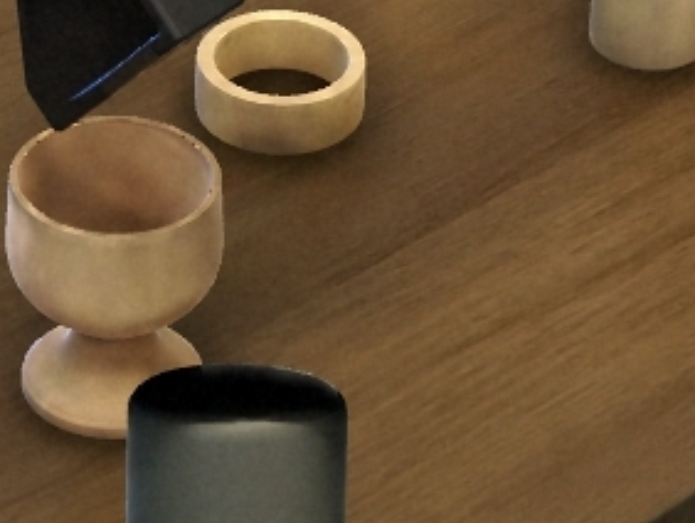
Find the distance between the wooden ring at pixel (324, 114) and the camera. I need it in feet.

approximately 4.3 ft

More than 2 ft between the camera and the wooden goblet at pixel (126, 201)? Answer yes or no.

yes

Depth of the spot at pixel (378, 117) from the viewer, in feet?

approximately 4.3 ft

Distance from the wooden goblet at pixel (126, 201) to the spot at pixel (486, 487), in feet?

approximately 0.3 ft

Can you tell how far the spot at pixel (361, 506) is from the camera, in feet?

approximately 3.9 ft

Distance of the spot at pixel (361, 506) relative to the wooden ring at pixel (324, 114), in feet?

approximately 0.4 ft

